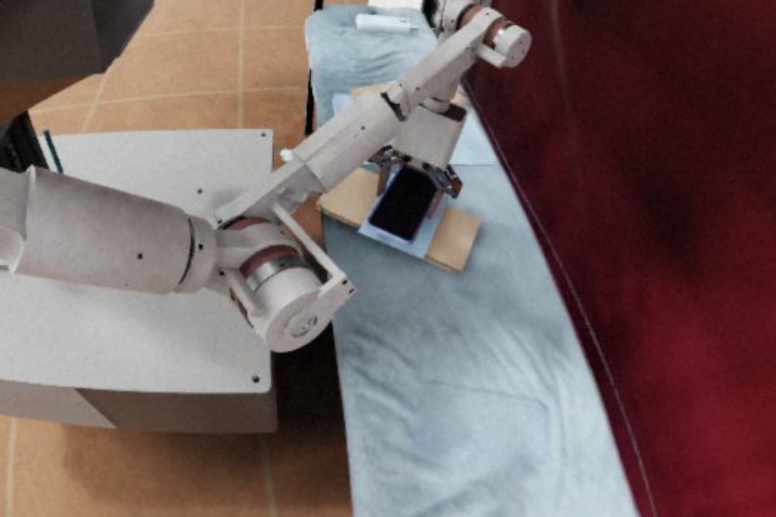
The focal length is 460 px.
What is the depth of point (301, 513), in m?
0.78
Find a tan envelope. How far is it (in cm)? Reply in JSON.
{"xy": [443, 246], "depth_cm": 69.4}
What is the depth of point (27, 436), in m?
0.75
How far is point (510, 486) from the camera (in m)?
0.46
